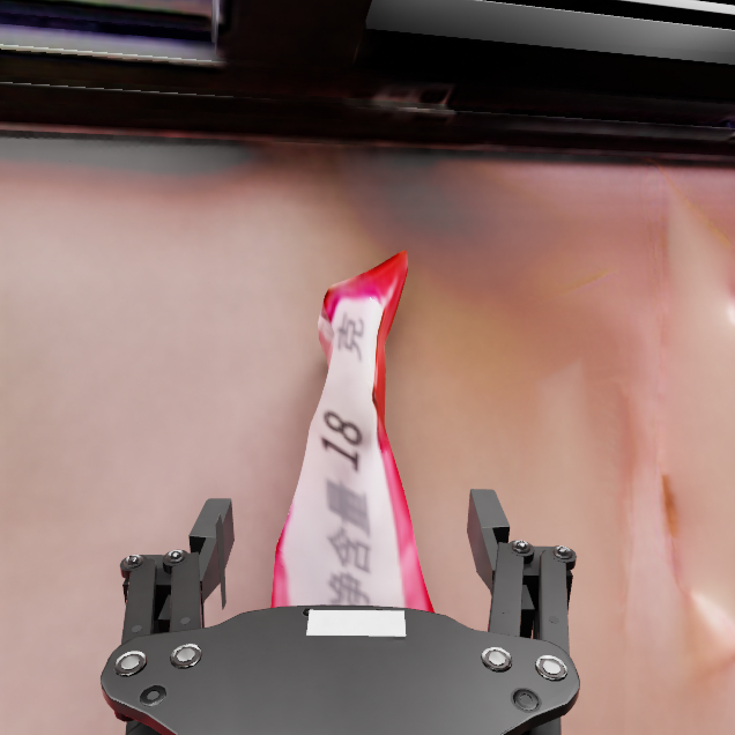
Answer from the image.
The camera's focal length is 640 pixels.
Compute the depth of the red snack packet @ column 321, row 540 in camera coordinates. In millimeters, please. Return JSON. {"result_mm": 198}
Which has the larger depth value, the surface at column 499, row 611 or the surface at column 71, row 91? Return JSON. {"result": "surface at column 71, row 91"}
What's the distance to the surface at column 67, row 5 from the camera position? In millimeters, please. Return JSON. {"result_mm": 254}
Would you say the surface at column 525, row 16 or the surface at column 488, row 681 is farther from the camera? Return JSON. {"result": "surface at column 525, row 16"}
